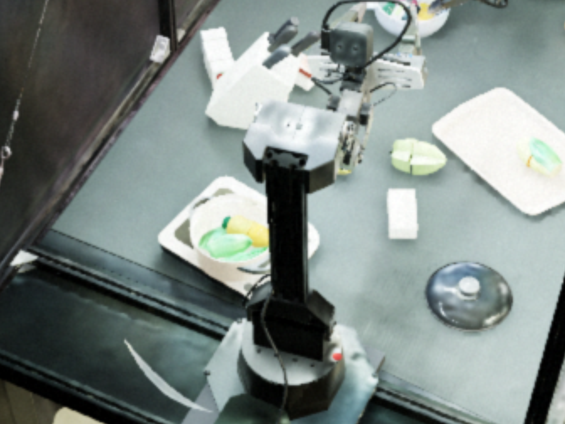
(1) How far does the pot lid @ column 466, row 310 sit from the white rectangular board @ column 480, row 125 (metres)?
Solution: 0.35
(2) please estimate depth for point column 189, row 201
Report lengths in metres.
Solution: 2.01
(3) Estimate the distance between the camera and the pot lid @ column 466, row 310. Report lengths in metres.
Solution: 1.87
(4) What depth does the camera see the white rectangular board @ column 480, row 125 at (metres)?
Solution: 2.10
